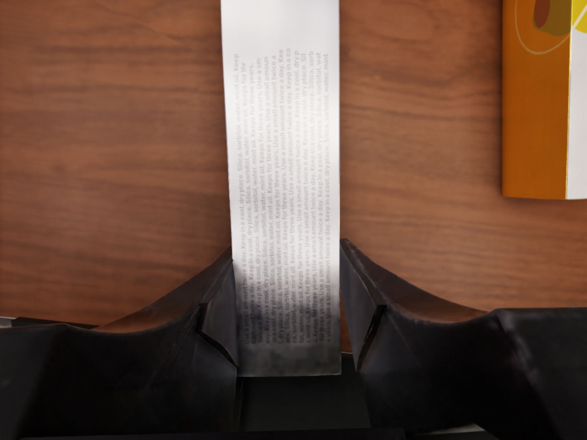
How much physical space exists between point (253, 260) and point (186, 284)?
0.100 ft

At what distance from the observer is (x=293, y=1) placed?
0.362 ft

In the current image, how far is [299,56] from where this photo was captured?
11.2 centimetres

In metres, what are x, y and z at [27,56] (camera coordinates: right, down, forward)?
(-0.131, -0.080, 0.152)

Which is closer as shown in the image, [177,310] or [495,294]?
[177,310]

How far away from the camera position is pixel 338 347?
0.12m

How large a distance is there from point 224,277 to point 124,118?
0.11m

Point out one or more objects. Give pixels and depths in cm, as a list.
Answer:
- silver toothpaste box (292, 135): 11.5 cm

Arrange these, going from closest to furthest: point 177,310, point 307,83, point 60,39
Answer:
point 177,310
point 307,83
point 60,39

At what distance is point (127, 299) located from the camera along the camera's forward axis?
166 mm

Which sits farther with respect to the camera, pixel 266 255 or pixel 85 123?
pixel 85 123

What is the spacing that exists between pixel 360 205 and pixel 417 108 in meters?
0.06

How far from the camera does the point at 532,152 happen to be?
0.14 m

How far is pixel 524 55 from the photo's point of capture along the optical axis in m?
0.14

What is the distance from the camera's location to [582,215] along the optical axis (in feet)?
0.53

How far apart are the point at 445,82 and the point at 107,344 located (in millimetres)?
173

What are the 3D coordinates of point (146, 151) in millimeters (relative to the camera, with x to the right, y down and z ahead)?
(-75, -35, 158)

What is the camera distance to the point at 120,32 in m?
0.15
